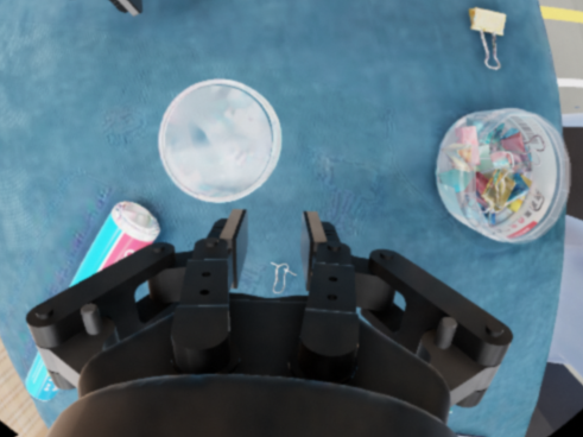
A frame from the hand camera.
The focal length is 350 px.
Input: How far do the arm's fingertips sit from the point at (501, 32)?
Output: 27.4 centimeters
